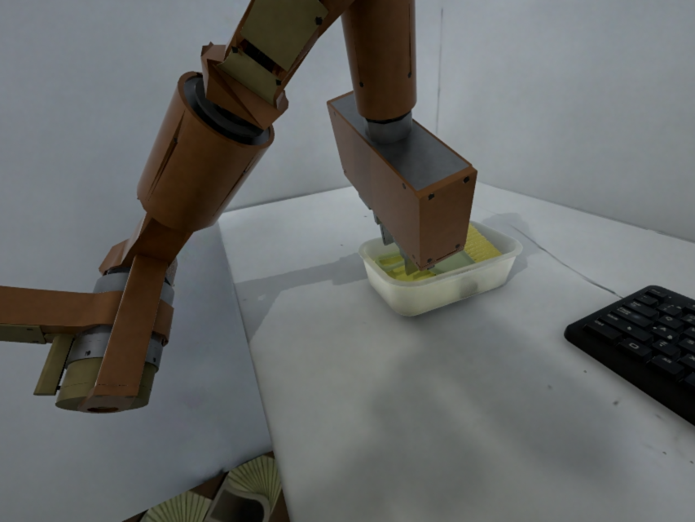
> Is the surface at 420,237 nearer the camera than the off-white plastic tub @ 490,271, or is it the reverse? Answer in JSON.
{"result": "surface at 420,237"}
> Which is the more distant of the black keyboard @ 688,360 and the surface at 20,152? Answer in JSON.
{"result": "surface at 20,152"}
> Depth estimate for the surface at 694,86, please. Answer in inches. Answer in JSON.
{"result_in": 15.9}
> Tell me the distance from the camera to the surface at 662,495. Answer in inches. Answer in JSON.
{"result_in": 7.5}
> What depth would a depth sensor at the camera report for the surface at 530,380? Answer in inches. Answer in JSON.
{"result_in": 10.7}
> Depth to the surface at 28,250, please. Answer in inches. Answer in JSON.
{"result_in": 24.9}
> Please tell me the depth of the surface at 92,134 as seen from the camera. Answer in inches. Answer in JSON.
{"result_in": 23.5}
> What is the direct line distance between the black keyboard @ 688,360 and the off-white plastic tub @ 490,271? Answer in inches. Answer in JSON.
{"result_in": 6.7}
